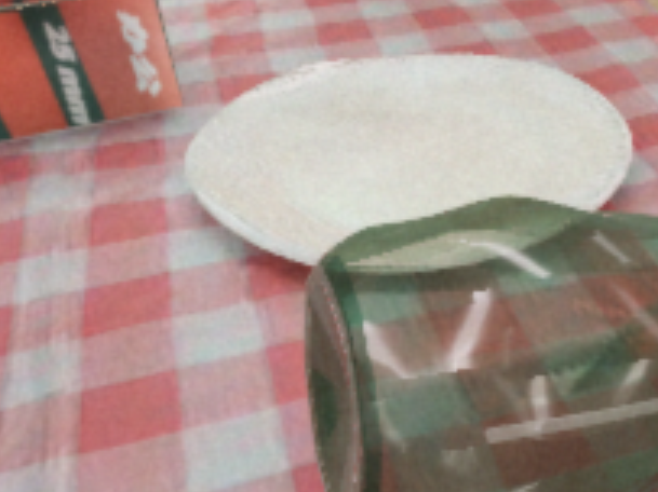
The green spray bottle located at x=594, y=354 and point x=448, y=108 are 30.4 centimeters apart.
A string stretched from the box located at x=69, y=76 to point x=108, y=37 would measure 2.7 centimeters.
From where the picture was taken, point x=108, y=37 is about 50.3 centimeters away.
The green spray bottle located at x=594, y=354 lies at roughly 20.8 centimeters from the camera.
